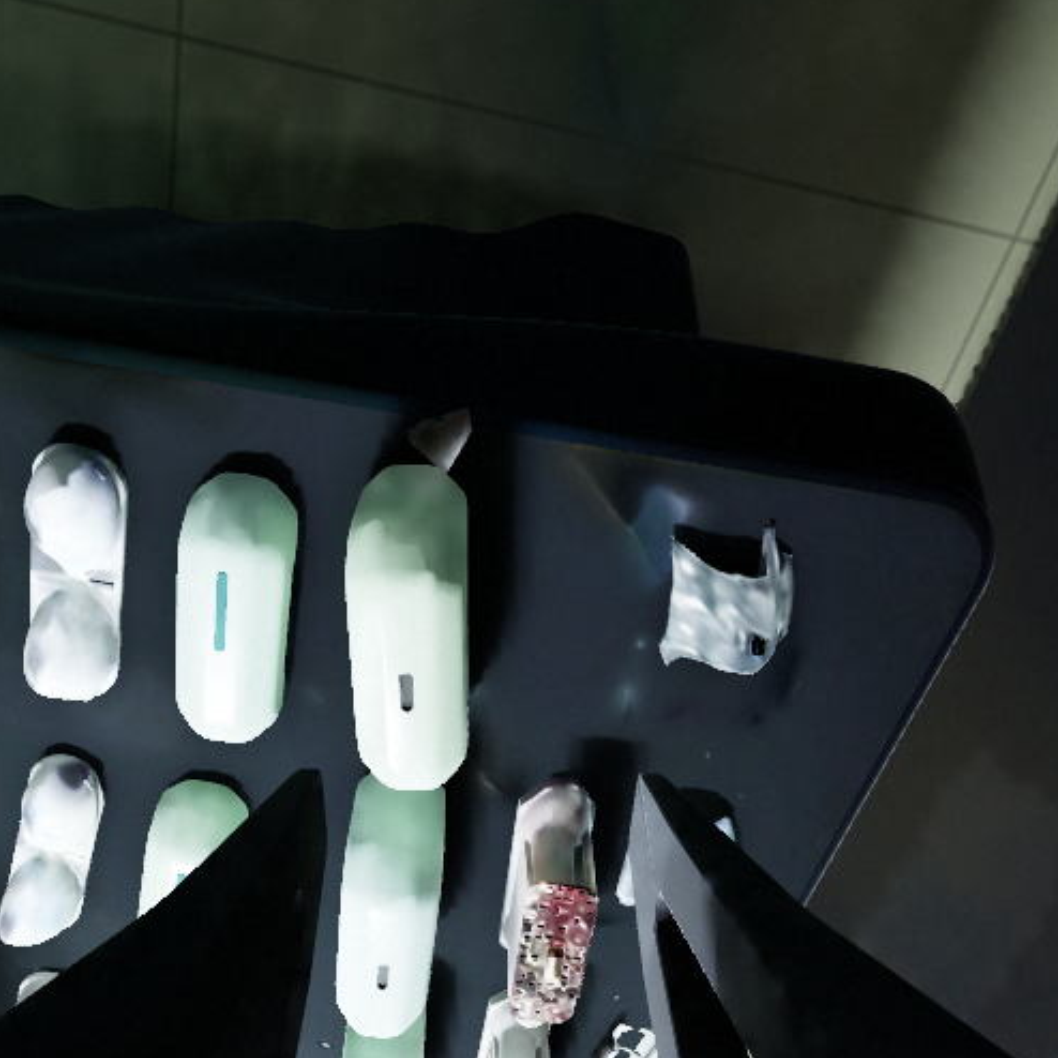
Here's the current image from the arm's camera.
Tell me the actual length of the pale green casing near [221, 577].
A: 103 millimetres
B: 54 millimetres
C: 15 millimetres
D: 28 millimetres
B
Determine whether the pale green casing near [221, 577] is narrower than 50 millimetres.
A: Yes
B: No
A
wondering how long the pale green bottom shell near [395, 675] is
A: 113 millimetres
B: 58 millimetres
B
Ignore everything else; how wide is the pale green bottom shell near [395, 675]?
20 millimetres
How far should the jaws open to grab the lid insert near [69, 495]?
18 millimetres
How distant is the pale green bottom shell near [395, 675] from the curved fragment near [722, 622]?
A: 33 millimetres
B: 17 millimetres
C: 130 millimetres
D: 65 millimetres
D
